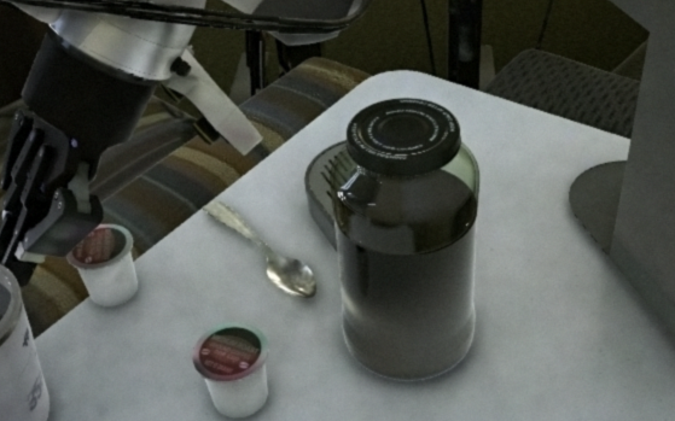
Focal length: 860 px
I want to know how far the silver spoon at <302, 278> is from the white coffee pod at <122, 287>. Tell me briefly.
About 136 millimeters apart.

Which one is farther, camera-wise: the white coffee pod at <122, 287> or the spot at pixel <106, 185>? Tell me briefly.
The spot at pixel <106, 185>, I'd say.

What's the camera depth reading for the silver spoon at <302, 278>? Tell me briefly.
About 660 millimeters from the camera.

